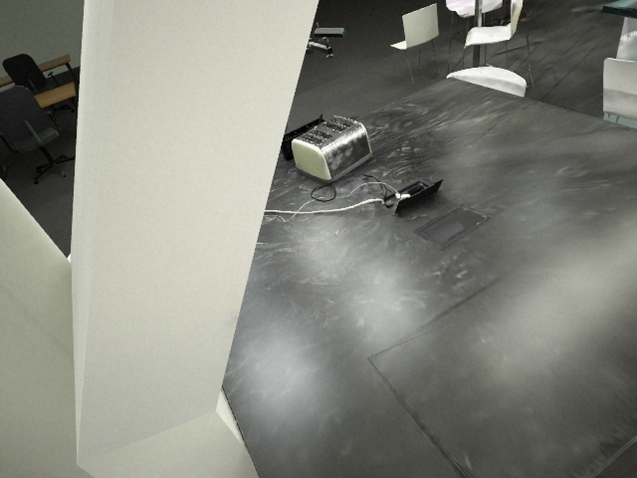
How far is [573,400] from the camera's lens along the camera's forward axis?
0.924 m

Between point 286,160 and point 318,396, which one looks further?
point 286,160

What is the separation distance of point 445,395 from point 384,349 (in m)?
0.199

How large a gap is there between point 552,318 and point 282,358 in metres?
0.734

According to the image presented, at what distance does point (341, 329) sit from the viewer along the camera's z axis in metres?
1.220

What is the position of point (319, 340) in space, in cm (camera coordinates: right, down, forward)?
(0.4, 29.2, 120.8)

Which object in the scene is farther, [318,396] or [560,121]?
[560,121]

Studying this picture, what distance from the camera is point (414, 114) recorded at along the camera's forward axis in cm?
217.2

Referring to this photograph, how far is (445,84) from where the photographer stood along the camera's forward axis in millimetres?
2368

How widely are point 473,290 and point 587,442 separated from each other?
1.514 ft

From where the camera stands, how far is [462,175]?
5.451 feet

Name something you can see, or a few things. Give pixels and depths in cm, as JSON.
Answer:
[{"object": "black outlet box lid", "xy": [433, 188], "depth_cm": 157.1}]

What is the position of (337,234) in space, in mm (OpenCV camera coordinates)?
(72, -17, 1559)

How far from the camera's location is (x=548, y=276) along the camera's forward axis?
119.4 centimetres

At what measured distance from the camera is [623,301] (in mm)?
1081

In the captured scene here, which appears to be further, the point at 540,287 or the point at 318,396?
the point at 540,287

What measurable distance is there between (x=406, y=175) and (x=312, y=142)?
426 millimetres

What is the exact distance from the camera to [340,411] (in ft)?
3.374
